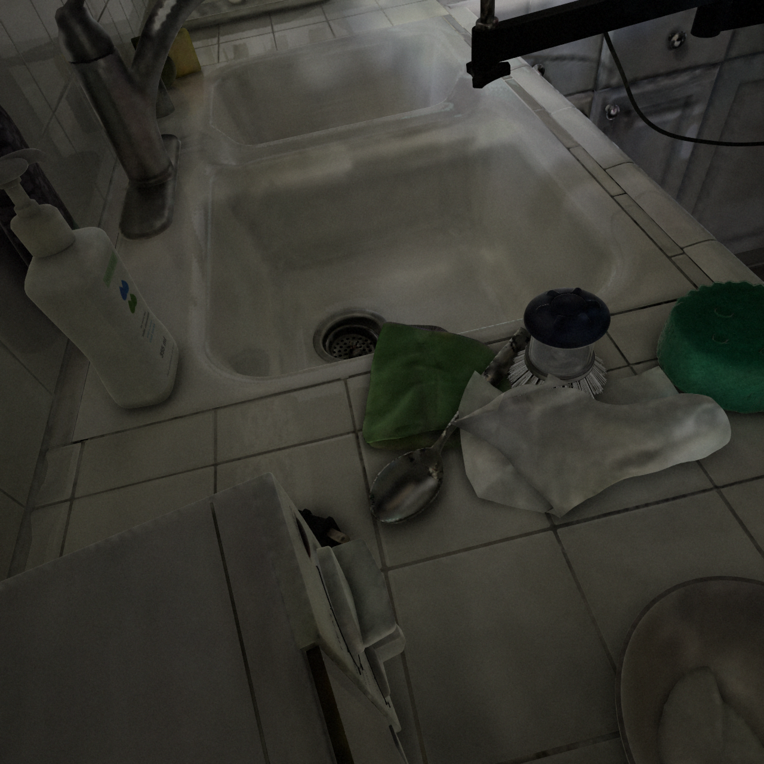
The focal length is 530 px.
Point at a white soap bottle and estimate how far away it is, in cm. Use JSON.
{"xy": [92, 263], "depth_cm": 36.6}
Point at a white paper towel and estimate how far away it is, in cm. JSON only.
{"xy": [560, 432], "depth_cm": 35.3}
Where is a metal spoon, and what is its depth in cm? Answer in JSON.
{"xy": [400, 478], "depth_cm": 37.3}
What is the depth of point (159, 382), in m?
0.442
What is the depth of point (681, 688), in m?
0.271
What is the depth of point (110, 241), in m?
0.398
